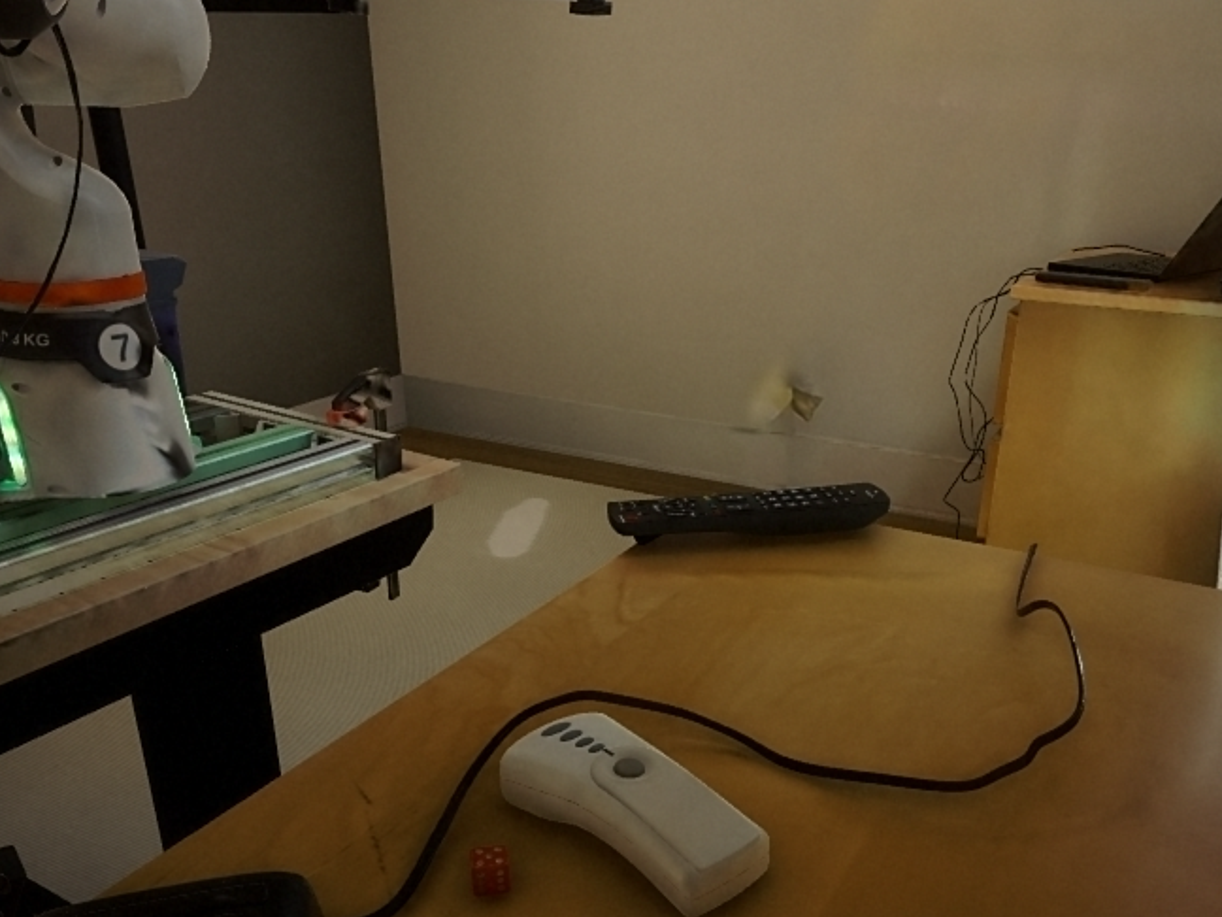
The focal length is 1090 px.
how wide the white remote seen at column 698, row 866 is? -> The white remote seen at column 698, row 866 measures 1.8 in across.
which one is more distant the black cord seen at column 753, row 744 or the white remote seen at column 698, row 866 -> Comparing the white remote seen at column 698, row 866 and the black cord seen at column 753, row 744, the more distant object is the black cord.
what is distance between the white remote seen at column 698, row 866 and the black cord seen at column 753, row 744 -> The white remote seen at column 698, row 866 and the black cord seen at column 753, row 744 are 4.9 in apart.
